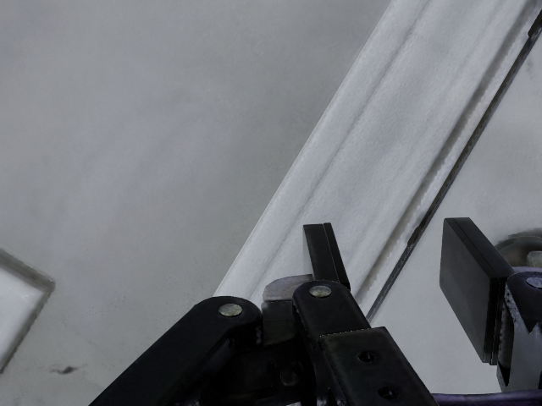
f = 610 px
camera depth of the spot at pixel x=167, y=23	29.1 centimetres.
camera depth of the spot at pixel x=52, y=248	28.3 centimetres.
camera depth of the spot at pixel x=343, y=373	9.1 centimetres.
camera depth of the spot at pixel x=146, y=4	29.1 centimetres.
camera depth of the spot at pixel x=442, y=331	30.3 centimetres.
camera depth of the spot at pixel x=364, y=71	28.2 centimetres.
